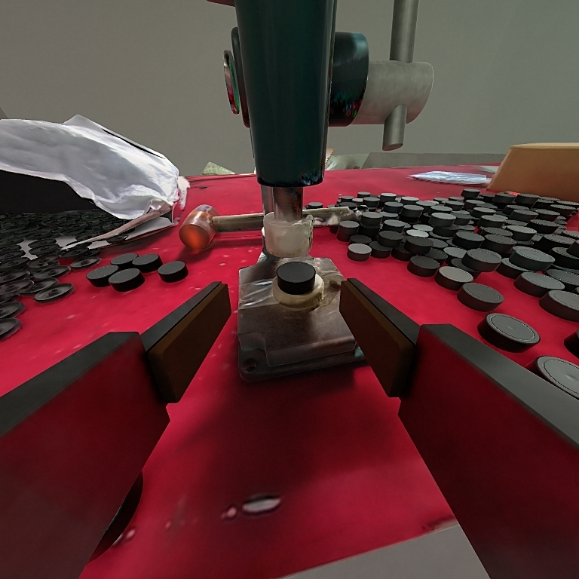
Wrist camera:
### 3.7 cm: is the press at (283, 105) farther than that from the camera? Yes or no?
yes

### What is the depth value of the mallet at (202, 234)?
Approximately 30 cm.

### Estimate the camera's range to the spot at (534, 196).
The depth is 40 cm.

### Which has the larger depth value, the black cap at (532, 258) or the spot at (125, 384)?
The black cap at (532, 258) is further away.

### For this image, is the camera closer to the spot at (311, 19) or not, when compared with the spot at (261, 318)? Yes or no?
yes

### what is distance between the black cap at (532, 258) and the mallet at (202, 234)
Somewhere around 44 cm.

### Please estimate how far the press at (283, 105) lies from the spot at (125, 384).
~12 cm

